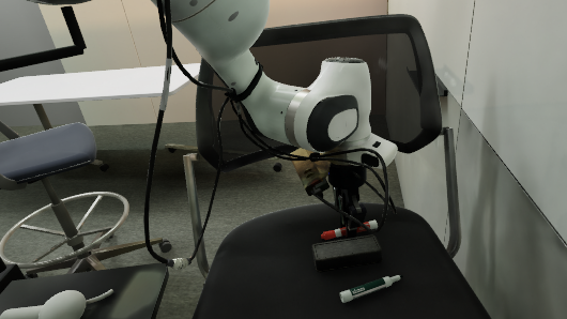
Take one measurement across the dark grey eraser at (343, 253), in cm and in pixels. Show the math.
Actual size ≈ 12.9 cm
Edge pixels: (313, 258), (381, 247)
Size in the image = √((381 − 313)² + (258 − 247)²) = 69 px
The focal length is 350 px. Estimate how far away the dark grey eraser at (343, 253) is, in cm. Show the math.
Depth = focal length × actual size ÷ size in the image = 350 × 12.9 ÷ 69 = 65.4 cm
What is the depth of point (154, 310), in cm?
54.2
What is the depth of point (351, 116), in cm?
54.4
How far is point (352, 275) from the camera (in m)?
0.650
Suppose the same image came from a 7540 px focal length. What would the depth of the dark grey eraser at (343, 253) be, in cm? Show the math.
Depth = focal length × actual size ÷ size in the image = 7540 × 12.9 ÷ 69 = 1409.7 cm
